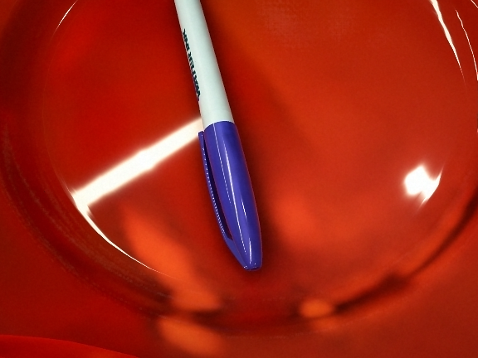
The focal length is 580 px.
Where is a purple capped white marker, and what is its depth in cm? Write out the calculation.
Pixel: (205, 53)
Opposite edges: (189, 65), (216, 58)
Size in the image = √((216 − 189)² + (65 − 58)²) = 28 px
Physical size ≈ 1.0 cm
Depth = focal length × physical size ÷ size in the image = 580 × 1.0 ÷ 28 = 20.7 cm
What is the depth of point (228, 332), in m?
0.174
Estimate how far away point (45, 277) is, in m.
0.176
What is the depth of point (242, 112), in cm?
21.7
